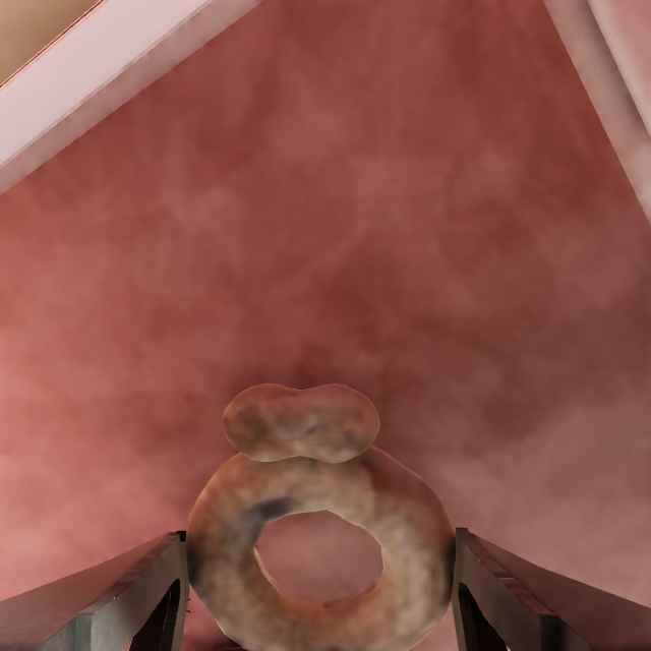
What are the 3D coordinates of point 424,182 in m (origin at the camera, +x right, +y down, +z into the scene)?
(0.021, -0.030, 0.159)

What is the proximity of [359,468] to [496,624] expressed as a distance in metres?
0.041

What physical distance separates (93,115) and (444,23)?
7.3 cm

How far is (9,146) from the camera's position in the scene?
0.040 m

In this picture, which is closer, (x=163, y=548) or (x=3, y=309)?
(x=163, y=548)

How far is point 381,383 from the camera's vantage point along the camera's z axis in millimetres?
187

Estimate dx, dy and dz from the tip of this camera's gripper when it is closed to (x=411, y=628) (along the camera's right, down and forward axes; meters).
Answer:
(0.020, 0.014, -0.008)

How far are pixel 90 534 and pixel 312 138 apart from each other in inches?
5.35

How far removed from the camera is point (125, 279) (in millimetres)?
173

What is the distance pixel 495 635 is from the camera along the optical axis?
0.156m

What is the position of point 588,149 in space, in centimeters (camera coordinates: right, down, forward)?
(5.4, -3.6, 15.4)

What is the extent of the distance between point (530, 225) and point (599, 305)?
0.028 metres

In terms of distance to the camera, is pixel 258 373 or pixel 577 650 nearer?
pixel 577 650

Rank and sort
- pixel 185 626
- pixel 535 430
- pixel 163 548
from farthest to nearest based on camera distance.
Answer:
pixel 185 626 → pixel 535 430 → pixel 163 548

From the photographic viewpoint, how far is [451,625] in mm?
236

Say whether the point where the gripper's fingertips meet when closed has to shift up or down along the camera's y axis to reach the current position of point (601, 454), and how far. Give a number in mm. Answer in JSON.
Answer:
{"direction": "up", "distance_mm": 19}

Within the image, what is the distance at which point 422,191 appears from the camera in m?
0.160

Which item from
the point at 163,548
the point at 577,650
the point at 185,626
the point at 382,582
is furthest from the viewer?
the point at 185,626

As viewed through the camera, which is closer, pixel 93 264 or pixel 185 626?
pixel 93 264

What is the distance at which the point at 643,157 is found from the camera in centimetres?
15.6

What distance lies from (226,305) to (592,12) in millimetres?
98

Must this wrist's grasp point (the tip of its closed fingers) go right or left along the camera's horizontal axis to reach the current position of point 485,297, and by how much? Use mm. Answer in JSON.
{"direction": "right", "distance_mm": 38}

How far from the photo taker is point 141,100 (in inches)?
5.95

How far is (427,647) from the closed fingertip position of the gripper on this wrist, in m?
0.092

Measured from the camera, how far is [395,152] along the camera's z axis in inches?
6.11

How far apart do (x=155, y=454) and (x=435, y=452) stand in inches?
2.96

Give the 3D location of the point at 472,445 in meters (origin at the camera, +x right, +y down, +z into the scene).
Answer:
(0.039, 0.031, 0.196)
